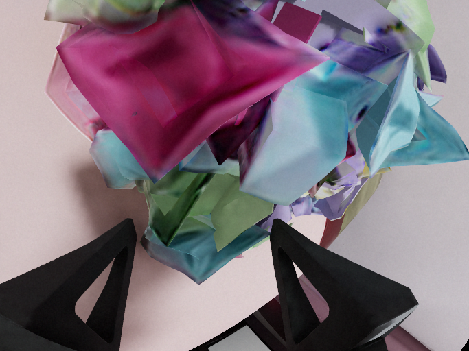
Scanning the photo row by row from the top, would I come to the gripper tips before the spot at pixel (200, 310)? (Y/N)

Y

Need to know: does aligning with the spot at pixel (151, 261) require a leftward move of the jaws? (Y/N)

Y

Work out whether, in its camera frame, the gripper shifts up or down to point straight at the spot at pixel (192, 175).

Up

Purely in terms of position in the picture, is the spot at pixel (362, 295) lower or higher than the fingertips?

Lower

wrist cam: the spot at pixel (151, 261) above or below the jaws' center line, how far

Down: 5.2 centimeters

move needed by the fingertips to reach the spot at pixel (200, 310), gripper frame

Left: 0.7 centimeters; down: 17.1 centimeters; forward: 3.2 centimeters

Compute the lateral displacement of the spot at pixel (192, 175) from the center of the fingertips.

Left: 0.5 centimeters

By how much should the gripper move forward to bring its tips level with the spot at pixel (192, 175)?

1.3 centimeters

